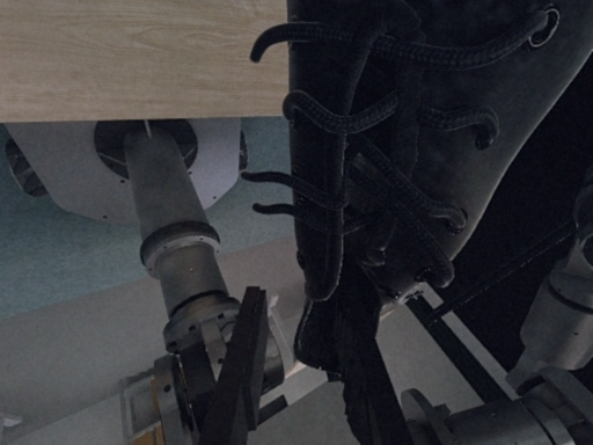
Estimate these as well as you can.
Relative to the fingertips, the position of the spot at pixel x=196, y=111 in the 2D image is higher.
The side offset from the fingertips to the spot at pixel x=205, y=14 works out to 11.8 cm to the left.
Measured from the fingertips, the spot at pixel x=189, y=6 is 37.7 cm away.
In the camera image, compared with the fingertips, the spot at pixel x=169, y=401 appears lower.
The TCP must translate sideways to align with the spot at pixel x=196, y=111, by 16.1 cm to the left.
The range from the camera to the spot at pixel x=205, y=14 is 31.3 cm.
